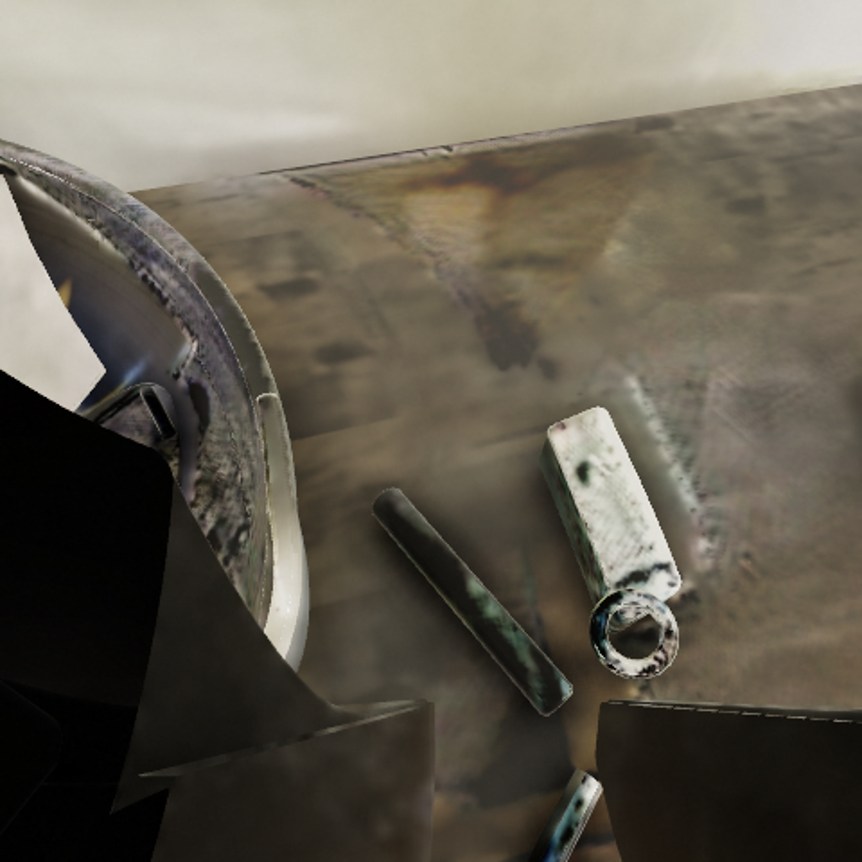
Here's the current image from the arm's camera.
(1) Tell me how long the white rectangular block at (607,534) is, end to end.
1) 12.6 centimeters
2) 22.5 centimeters
3) 3.9 centimeters
4) 7.0 centimeters
Solution: 4
(2) Any idea how wide the white rectangular block at (607,534) is?
1) 2.5 centimeters
2) 1.3 centimeters
Solution: 1
(3) Which one is more distant from the lens: the slim metallic bar at (573,823) or the slim dark bar at (395,510)?
1) the slim metallic bar
2) the slim dark bar
Solution: 2
